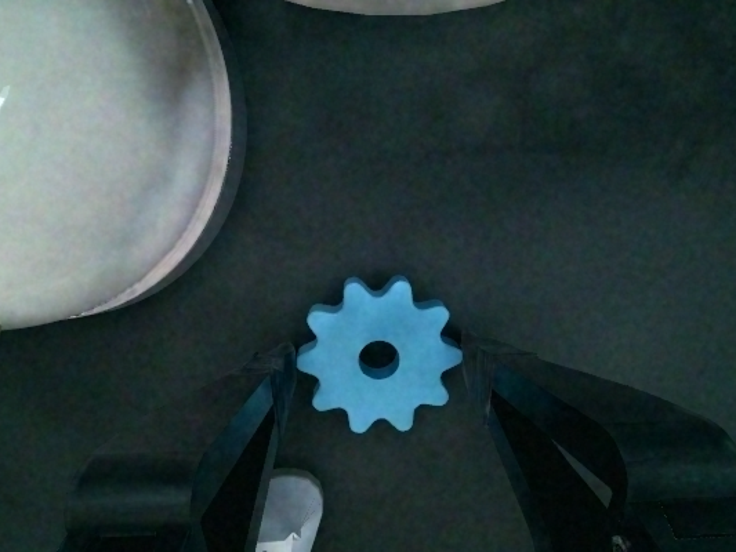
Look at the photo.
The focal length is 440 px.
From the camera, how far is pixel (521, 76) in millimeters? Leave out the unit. 136
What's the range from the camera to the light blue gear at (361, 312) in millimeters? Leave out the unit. 140
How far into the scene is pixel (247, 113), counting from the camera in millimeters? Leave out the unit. 135
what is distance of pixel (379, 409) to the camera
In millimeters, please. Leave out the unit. 147
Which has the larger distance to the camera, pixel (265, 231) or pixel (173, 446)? pixel (265, 231)
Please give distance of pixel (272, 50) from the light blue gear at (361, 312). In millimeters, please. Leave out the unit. 83
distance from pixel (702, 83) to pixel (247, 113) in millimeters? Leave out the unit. 140
